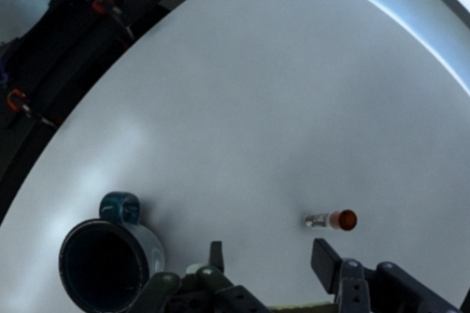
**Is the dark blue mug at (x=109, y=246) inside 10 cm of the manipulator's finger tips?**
no

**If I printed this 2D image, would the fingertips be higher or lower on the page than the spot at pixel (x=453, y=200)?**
In the 2D image, the fingertips appear lower than the spot at pixel (x=453, y=200).

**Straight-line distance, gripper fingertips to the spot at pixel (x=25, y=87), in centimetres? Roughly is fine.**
Right now, the spot at pixel (x=25, y=87) is 44 cm from the gripper tips.

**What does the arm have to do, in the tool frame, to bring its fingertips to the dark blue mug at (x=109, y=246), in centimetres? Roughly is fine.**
The fingertips will meet the dark blue mug at (x=109, y=246) after a gripper-frame move of 17 cm to the left, 6 cm down and 12 cm forward.

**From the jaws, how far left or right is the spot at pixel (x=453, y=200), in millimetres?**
To line the gripper up with the spot at pixel (x=453, y=200), it needs to move 385 mm to the right.

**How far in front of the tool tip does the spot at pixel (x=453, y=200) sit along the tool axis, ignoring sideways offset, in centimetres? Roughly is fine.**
The approach depth from the fingertips to the spot at pixel (x=453, y=200) is about 15 cm.

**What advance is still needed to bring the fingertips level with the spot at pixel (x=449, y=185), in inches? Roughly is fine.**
The forward offset of the spot at pixel (x=449, y=185) from the gripper's fingertips along the tool axis is 6 in.

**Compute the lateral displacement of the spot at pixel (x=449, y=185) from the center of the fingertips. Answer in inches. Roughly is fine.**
The lateral move that lines the hand up with the spot at pixel (x=449, y=185) is 15 in to the right.

